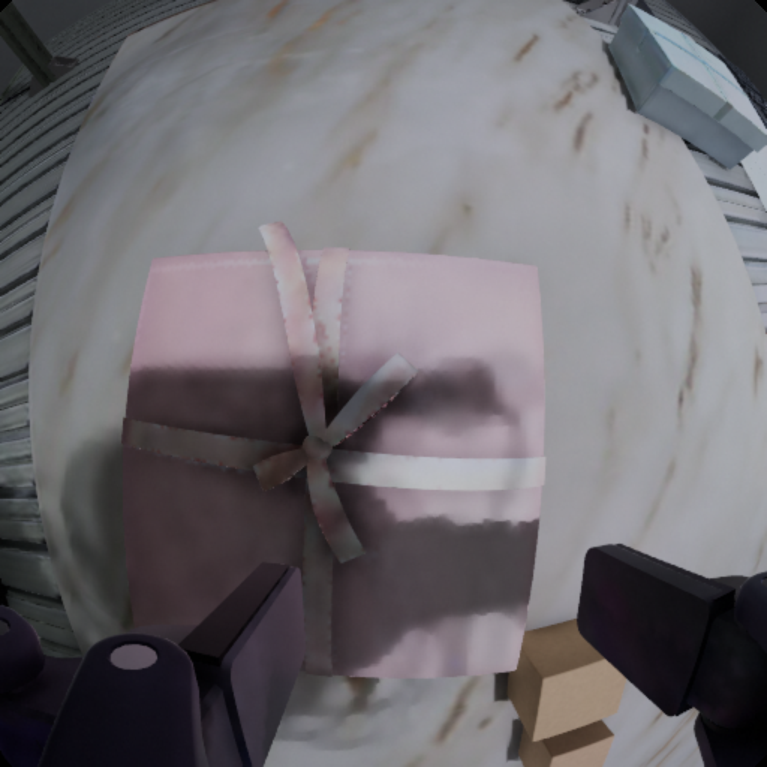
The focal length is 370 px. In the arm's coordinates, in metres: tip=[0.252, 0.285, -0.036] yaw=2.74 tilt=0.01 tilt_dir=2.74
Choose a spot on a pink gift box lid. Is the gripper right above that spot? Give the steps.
Pink gift box lid: at (408, 534)
Going straight down, the gripper lands at: (426, 548)
Gap right in the image ~ -0.006 m
Gap up in the image ~ 0.005 m
Image right, in the arm's axes = (cos(yaw), sin(yaw)) = (cos(2.74), sin(2.74)) = (-0.920, 0.391)
Image up, in the arm's axes = (-sin(yaw), cos(yaw)) = (-0.391, -0.920)
Move = gap right * image right + gap up * image up = -0.006 * (-0.920, 0.391) + 0.005 * (-0.391, -0.920) = (0.004, -0.007) m
Target = tip + move = (0.252, 0.285) + (0.004, -0.007) = (0.256, 0.278) m
Length of the move = sqrt(0.004**2 + (-0.007)**2) = 0.008 m
Lined up (within 0.02 m)? 0.008 < 0.02, so yes
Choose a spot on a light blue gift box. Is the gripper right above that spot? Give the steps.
Light blue gift box: at (653, 108)
Going straight down, the gripper lands at: (426, 548)
Gap right in the image ~ 0.240 m
Gap up in the image ~ 0.321 m
Image right, in the arm's axes = (cos(yaw), sin(yaw)) = (cos(2.74), sin(2.74)) = (-0.920, 0.391)
Image up, in the arm's axes = (-sin(yaw), cos(yaw)) = (-0.391, -0.920)
Move = gap right * image right + gap up * image up = 0.240 * (-0.920, 0.391) + 0.321 * (-0.391, -0.920) = (-0.346, -0.201) m
Target = tip + move = (0.252, 0.285) + (-0.346, -0.201) = (-0.094, 0.084) m
Length of the move = sqrt((-0.346)**2 + (-0.201)**2) = 0.400 m
Lined up (within 0.02 m)? 0.400 >= 0.02, so no
